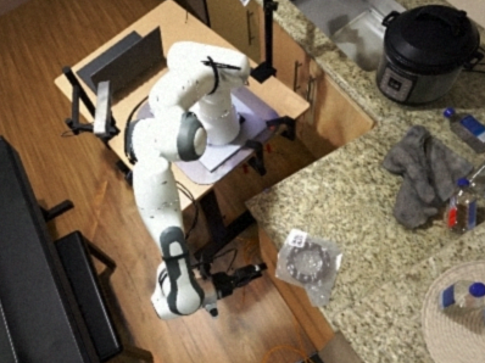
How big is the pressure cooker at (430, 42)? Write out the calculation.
Physical size ≈ 32.4 cm
Opposite edges: (430, 4), (430, 104)
Size in pixels = 104 - 4 = 100 px
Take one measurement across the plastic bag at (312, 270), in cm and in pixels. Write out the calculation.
Physical size ≈ 17.6 cm
Opposite edges: (278, 259), (334, 277)
Size in pixels = √((334 - 278)² + (277 - 259)²) = 59 px
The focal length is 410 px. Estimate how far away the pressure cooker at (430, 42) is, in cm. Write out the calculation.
Distance = focal length × physical size / size in pixels = 410 × 32.4 / 100 = 132.8 cm
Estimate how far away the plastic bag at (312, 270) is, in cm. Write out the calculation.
Distance = focal length × physical size / size in pixels = 410 × 17.6 / 59 = 122.3 cm
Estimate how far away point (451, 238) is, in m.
1.245
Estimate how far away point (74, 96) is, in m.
1.353
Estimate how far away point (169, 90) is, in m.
0.995
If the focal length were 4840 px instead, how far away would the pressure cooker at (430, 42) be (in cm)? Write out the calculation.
Distance = focal length × physical size / size in pixels = 4840 × 32.4 / 100 = 1568.2 cm
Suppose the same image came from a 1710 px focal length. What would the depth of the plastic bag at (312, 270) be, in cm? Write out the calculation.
Distance = focal length × physical size / size in pixels = 1710 × 17.6 / 59 = 510.1 cm
